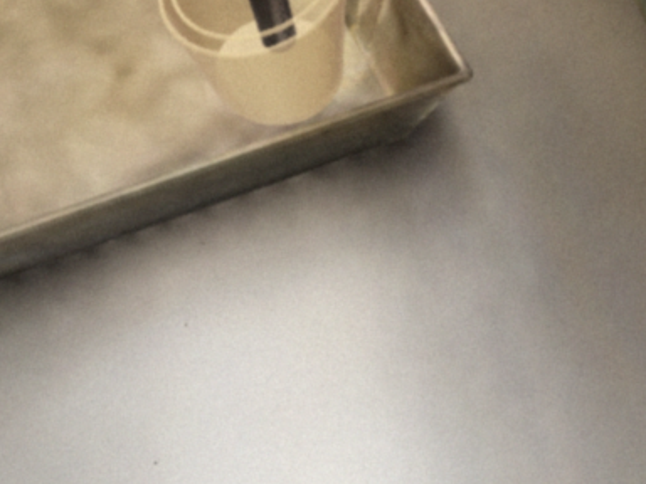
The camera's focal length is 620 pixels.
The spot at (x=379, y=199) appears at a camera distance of 24.8 cm.
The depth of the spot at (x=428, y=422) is 21.7 cm.
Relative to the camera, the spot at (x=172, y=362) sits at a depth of 22.9 cm.
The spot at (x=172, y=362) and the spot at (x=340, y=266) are 7.2 cm apart.
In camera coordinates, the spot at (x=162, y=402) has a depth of 22.5 cm.
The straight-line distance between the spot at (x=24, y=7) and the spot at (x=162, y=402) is 19.9 cm.
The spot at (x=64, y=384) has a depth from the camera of 22.9 cm.
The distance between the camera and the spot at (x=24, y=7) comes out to 29.0 cm.
